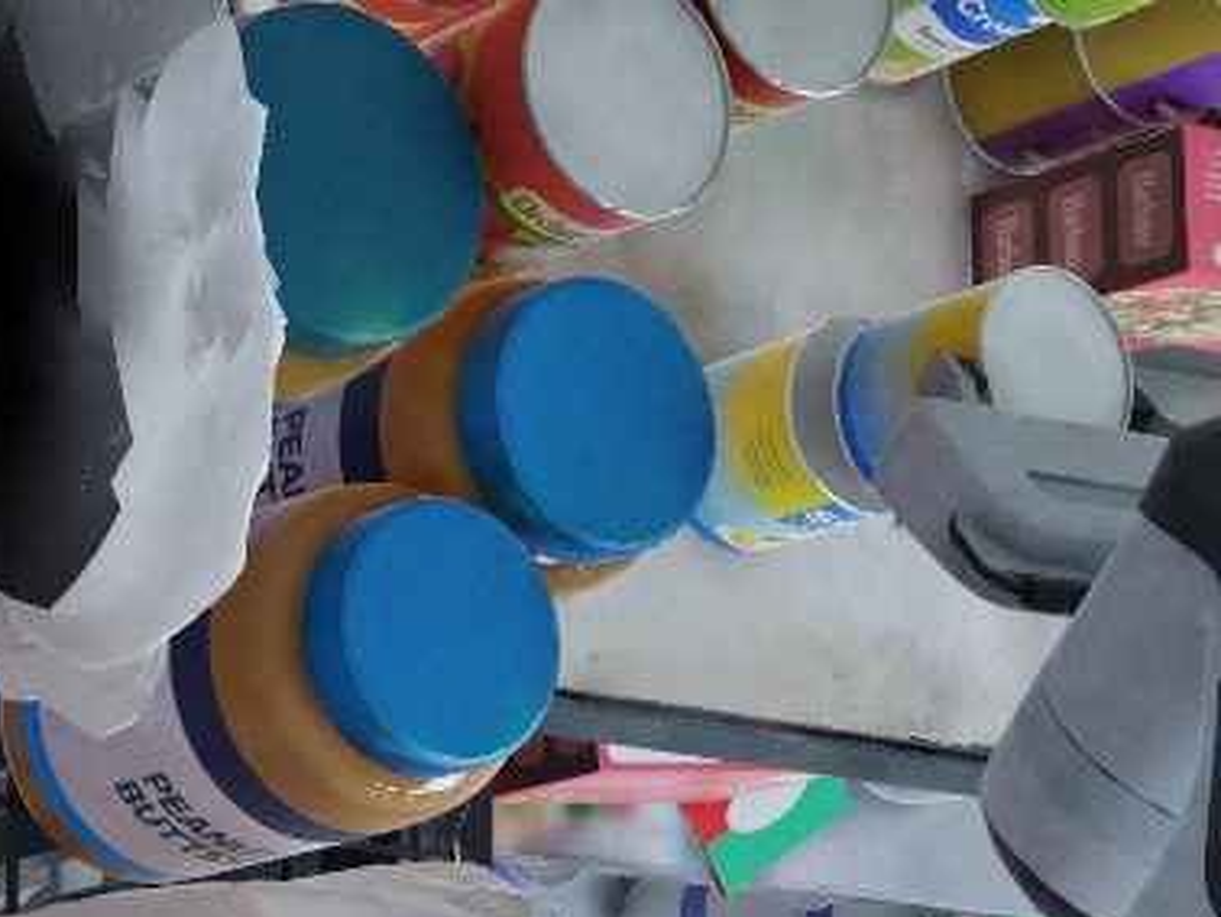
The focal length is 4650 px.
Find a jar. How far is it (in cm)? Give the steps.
Location: (383, 610)
Edges: (398, 506), (464, 770)
Span in the image = √((464 − 398)² + (770 − 506)²) = 272 px
Actual span ≈ 8.5 cm
Depth = focal length × actual span / span in the image = 4650 × 8.5 / 272 = 145.3 cm
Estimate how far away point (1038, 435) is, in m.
1.583
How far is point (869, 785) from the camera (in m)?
2.540
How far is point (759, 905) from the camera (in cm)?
287.0
